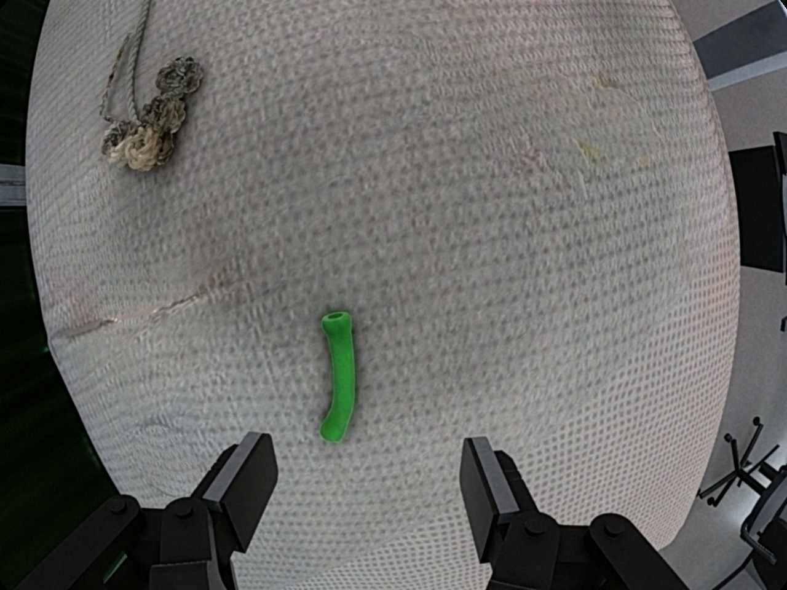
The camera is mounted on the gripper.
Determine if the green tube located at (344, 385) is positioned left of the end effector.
Yes.
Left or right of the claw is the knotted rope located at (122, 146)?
Left.
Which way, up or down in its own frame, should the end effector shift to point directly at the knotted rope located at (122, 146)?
Up.
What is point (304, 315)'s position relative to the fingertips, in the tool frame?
Left by 4.2 centimeters / up by 2.8 centimeters / forward by 9.1 centimeters.
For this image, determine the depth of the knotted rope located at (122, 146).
14.1 centimeters.
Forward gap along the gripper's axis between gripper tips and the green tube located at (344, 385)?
7.9 centimeters.
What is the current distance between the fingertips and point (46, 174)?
33.7 centimeters.
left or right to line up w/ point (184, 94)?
Left.
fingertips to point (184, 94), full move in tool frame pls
Left by 12.2 centimeters / up by 16.8 centimeters / forward by 8.5 centimeters.
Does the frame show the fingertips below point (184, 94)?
Yes.
